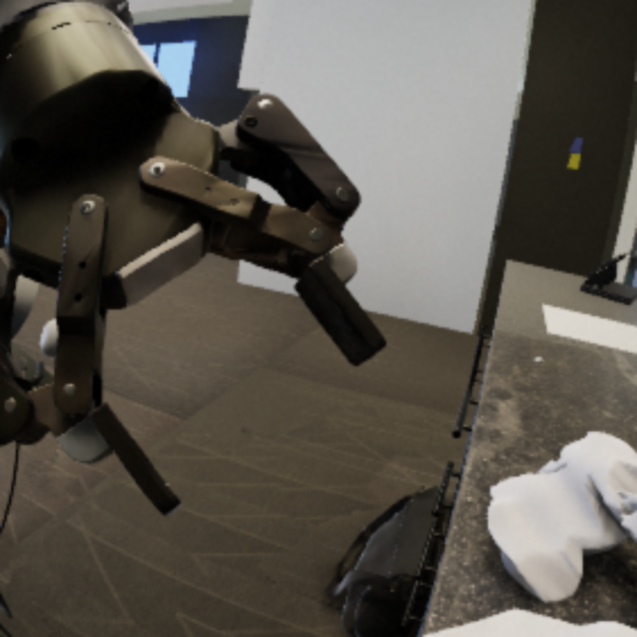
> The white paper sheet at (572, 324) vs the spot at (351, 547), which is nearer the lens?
white paper sheet at (572, 324)
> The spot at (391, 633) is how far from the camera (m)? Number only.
1.06
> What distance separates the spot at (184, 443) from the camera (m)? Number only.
1.93
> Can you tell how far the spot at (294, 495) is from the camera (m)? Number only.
1.69
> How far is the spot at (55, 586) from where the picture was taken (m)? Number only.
1.14
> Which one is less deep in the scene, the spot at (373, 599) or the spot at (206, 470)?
spot at (373, 599)
